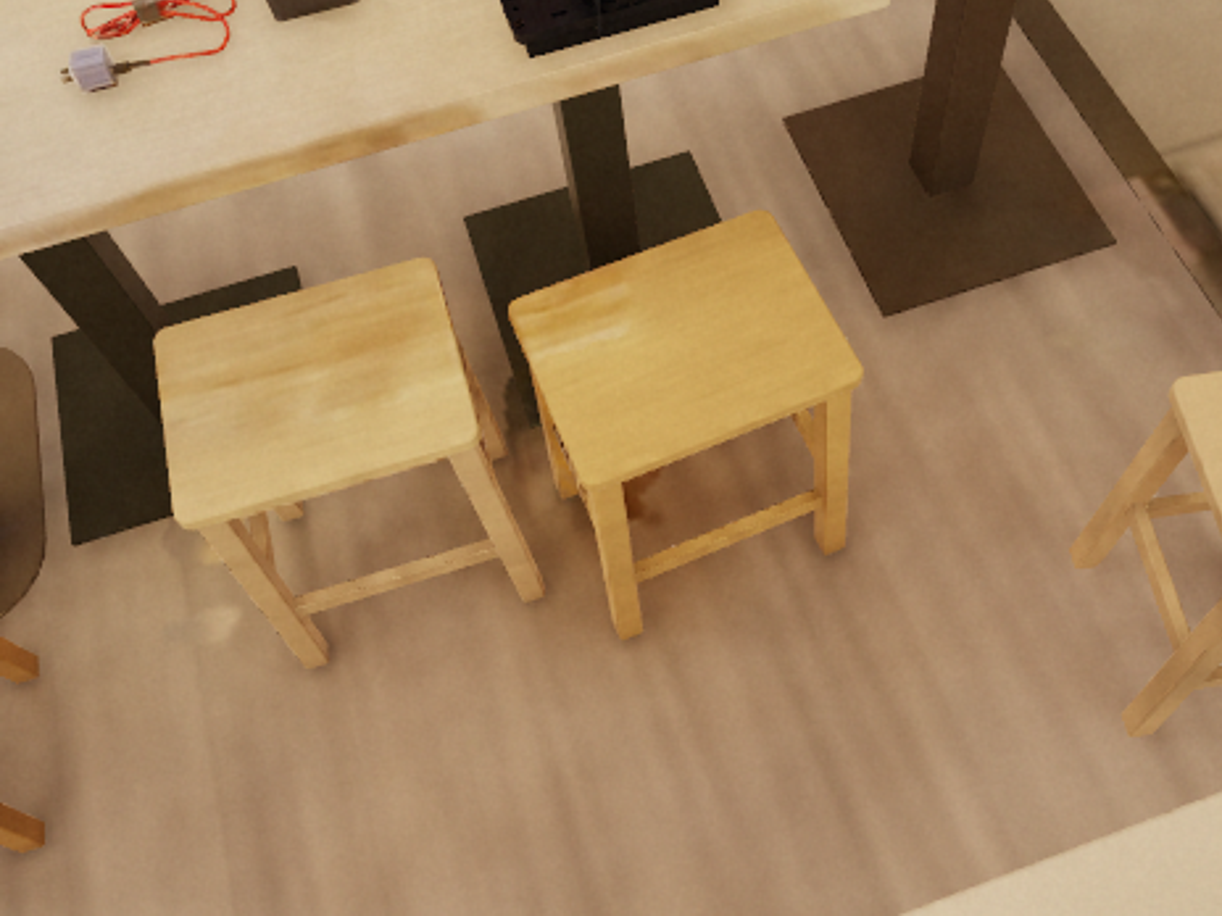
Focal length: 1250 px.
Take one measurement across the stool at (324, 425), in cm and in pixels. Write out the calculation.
Real size ≈ 37.8 cm
Edges: (288, 295), (371, 594)
Apparent size = √((371 − 288)² + (594 − 295)²) = 310 px
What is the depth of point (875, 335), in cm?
183.5
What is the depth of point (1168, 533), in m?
1.66
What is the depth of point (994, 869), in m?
1.46
